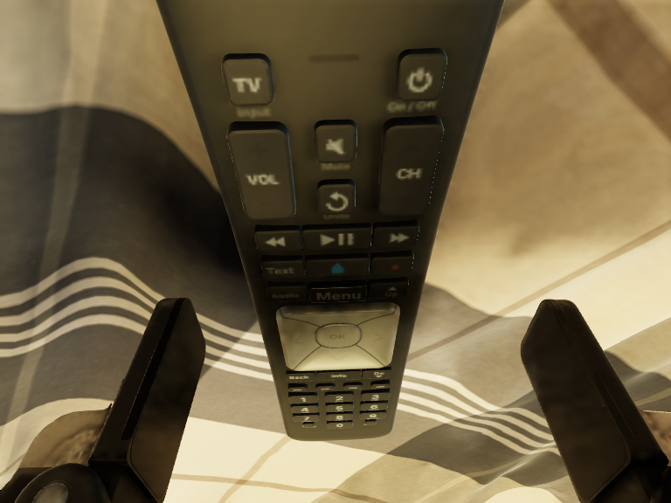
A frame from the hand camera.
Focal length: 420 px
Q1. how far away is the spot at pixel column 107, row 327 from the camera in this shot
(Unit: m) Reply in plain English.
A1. The estimated depth of the spot at pixel column 107, row 327 from the camera is 0.174 metres.

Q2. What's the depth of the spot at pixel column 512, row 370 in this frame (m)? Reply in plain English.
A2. Looking through the camera, the spot at pixel column 512, row 370 is about 0.201 metres away.

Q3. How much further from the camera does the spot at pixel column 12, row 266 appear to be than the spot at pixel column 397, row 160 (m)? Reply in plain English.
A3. Subtracting the depth of the spot at pixel column 397, row 160 from that of the spot at pixel column 12, row 266 gives 0.036 metres.

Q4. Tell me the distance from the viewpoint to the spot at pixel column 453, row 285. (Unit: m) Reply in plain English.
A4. From the viewpoint of this photo, the spot at pixel column 453, row 285 is 0.141 metres away.

